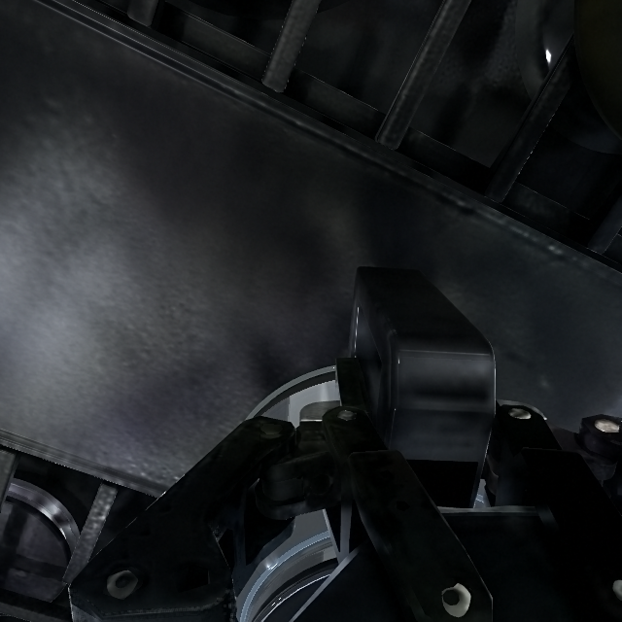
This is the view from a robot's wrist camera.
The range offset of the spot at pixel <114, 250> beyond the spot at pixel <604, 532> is 17.0 centimetres.
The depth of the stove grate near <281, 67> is 22.0 centimetres.
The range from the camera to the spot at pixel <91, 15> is 21.2 centimetres.
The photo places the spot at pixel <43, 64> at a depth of 22.1 centimetres.
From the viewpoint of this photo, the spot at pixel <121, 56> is 22.1 centimetres away.
